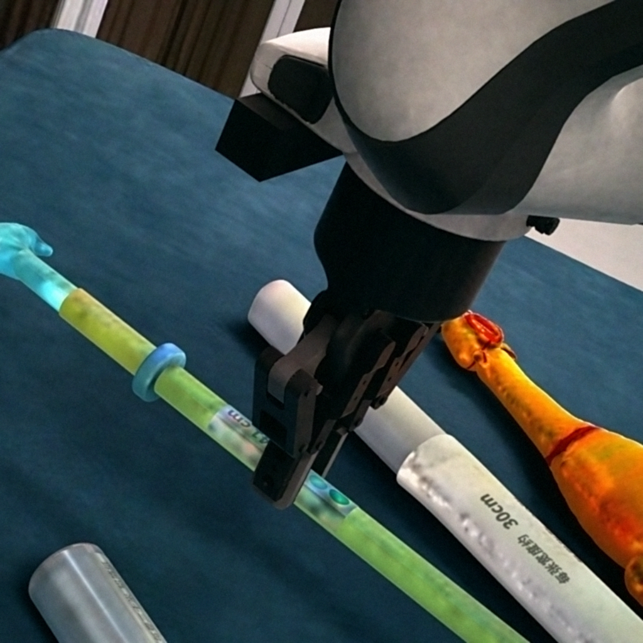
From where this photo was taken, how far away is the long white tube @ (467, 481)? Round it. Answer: About 34 in.
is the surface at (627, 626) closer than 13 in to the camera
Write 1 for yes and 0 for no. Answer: 0
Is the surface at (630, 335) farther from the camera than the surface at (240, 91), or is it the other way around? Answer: The surface at (240, 91).
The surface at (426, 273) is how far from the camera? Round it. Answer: About 25 in.
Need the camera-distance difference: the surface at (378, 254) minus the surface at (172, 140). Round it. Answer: About -20 in.
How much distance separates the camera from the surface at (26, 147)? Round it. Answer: About 42 in.
